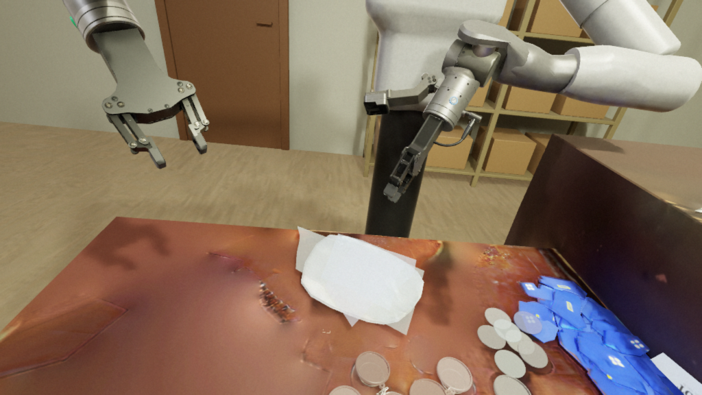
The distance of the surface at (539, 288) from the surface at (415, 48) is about 49 centimeters.
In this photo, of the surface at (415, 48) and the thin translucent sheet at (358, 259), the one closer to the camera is the thin translucent sheet at (358, 259).
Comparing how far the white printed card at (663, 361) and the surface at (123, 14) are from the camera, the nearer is the surface at (123, 14).
